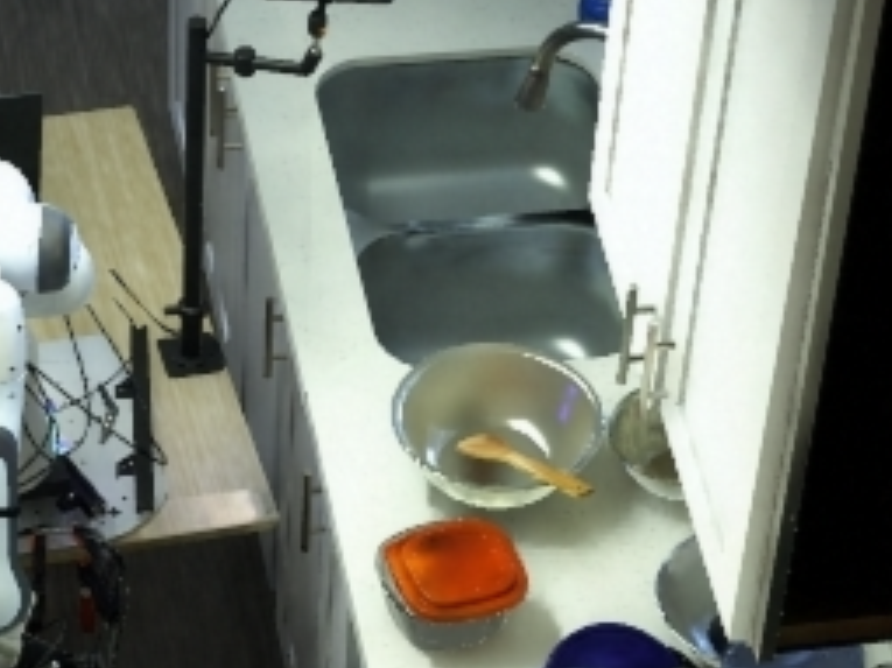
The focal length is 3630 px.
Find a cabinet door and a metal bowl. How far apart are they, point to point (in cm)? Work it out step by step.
Cabinet door: pixel (673, 50), depth: about 405.0 cm
Metal bowl: pixel (508, 407), depth: about 491.0 cm
Offset in the image plane: about 40.6 cm
Depth offset = 491.0 - 405.0 = 86.0 cm
Distance = sqrt(offset in the image plane^2 + depth offset^2) = sqrt(40.6^2 + 86.0^2) = 95.1 cm
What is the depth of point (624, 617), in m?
4.685
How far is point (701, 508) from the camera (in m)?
4.106
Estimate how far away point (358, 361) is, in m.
4.984
